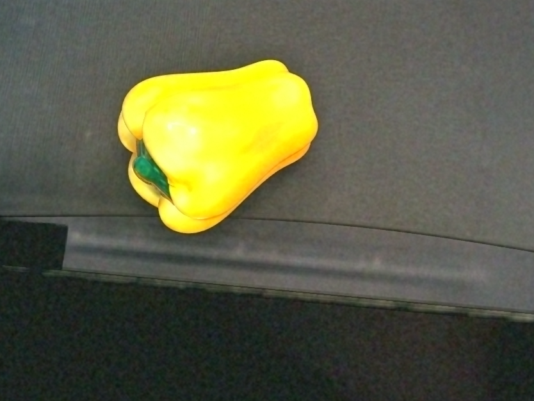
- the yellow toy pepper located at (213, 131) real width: 5.7 cm
